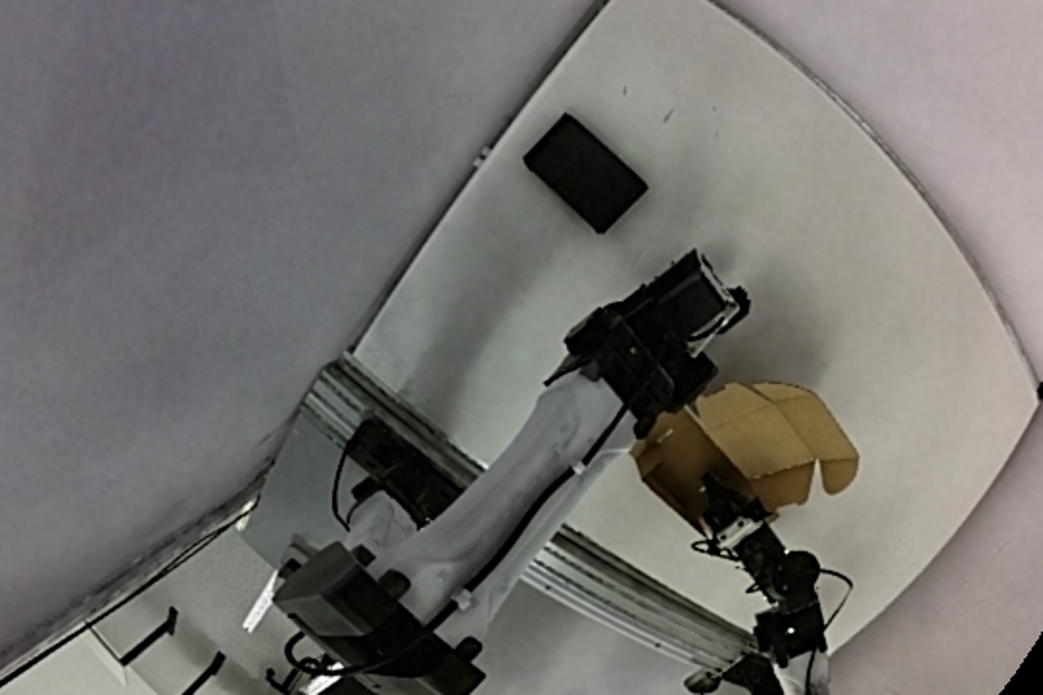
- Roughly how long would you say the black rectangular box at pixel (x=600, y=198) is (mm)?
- 132 millimeters
